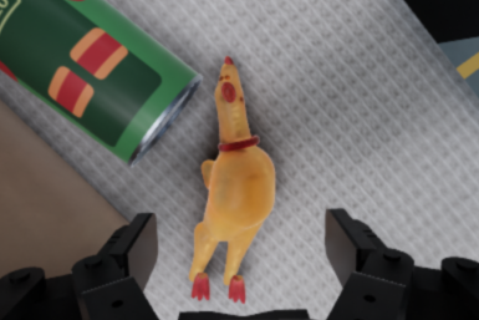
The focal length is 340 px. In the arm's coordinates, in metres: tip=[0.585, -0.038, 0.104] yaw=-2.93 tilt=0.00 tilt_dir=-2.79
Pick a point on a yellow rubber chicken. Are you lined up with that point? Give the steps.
Yellow rubber chicken: at (250, 167)
Where the gripper would land: (239, 189)
Error right in the image ≈ 0.007 m
Error up in the image ≈ 0.013 m
Image right, in the arm's axes = (cos(yaw), sin(yaw)) = (cos(-2.93), sin(-2.93)) = (-0.978, -0.210)
Image up, in the arm's axes = (-sin(yaw), cos(yaw)) = (0.210, -0.978)
Move = error right × image right + error up × image up = 0.007 × (-0.978, -0.210) + 0.013 × (0.210, -0.978) = (-0.004, -0.014) m
New position = tip + move = (0.585, -0.038) + (-0.004, -0.014) = (0.581, -0.052) m
Length of the move = √((-0.004)² + (-0.014)²) = 0.015 m
Lined up (within 0.02 m)? 0.015 < 0.02, so yes
